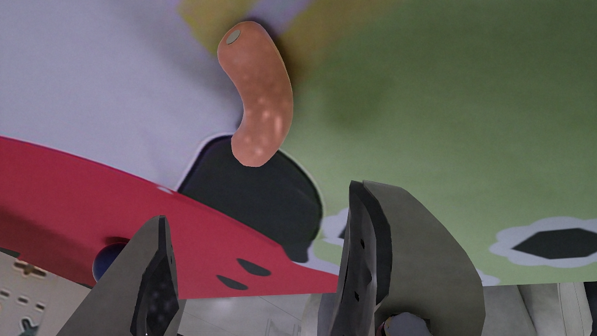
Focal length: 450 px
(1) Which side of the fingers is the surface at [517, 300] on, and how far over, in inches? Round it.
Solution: Right: 7 in
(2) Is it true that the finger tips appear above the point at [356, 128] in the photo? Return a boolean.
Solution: False
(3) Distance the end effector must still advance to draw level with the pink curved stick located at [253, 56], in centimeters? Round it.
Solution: Roughly 4 cm
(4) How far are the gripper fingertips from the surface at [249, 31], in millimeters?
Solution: Roughly 59 mm
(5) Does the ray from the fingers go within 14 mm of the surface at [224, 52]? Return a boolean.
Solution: False
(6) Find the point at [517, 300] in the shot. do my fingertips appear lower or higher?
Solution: Higher
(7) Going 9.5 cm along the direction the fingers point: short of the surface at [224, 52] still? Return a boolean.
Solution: False
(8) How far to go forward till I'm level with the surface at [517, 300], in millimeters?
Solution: Roughly 102 mm
